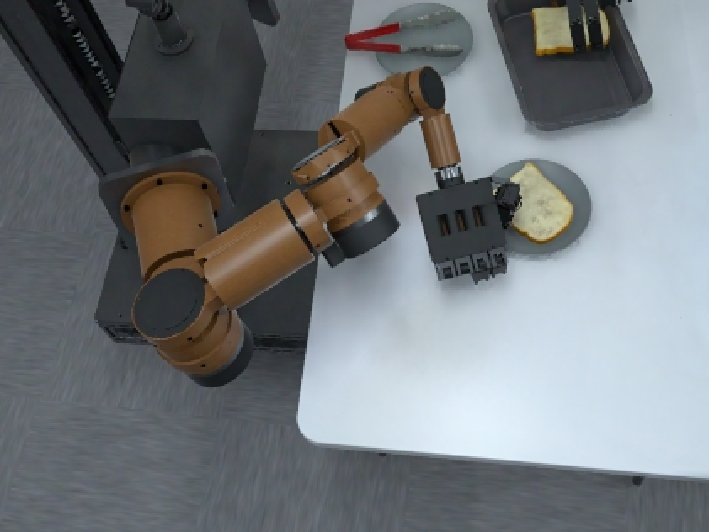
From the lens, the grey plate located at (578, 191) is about 1.71 m away.
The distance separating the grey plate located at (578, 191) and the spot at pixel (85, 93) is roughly 0.91 m.
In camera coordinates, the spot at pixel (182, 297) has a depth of 1.39 m.
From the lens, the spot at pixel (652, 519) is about 2.16 m away.
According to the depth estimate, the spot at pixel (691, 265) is 1.63 m from the camera.
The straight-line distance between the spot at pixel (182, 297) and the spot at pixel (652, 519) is 1.32 m.
